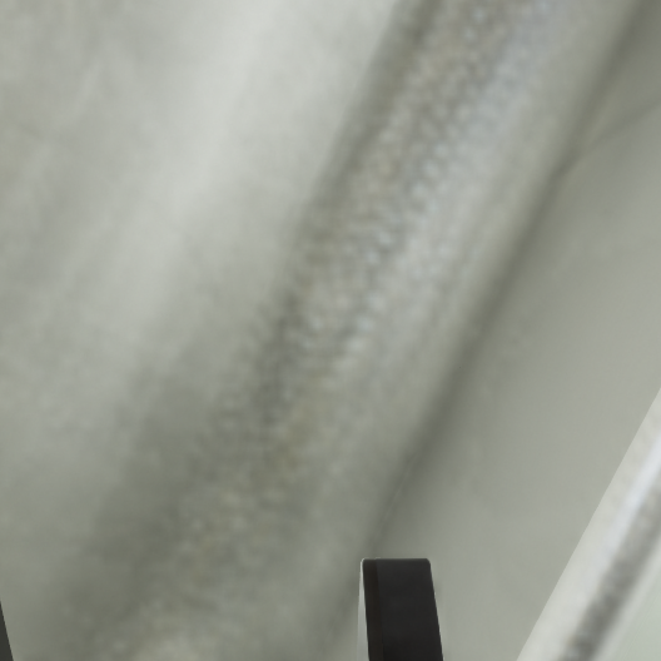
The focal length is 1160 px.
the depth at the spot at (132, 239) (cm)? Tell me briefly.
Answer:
Around 27.9 cm.
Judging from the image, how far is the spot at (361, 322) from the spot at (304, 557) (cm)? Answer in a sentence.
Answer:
It comes to 5.7 cm.
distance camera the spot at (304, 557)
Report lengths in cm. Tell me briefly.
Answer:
Looks like 27.7 cm.
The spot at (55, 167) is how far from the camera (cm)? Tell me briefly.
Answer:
Close to 27.6 cm.
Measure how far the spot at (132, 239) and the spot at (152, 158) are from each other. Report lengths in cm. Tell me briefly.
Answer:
About 2.0 cm apart.
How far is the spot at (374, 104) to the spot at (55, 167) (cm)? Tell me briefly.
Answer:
About 7.8 cm.
